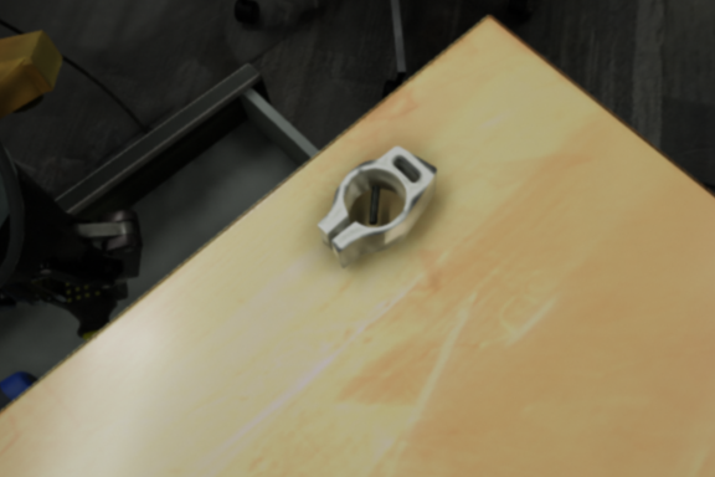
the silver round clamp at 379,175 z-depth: 10 in
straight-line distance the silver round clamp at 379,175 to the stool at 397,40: 42 in
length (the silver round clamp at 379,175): 2 in
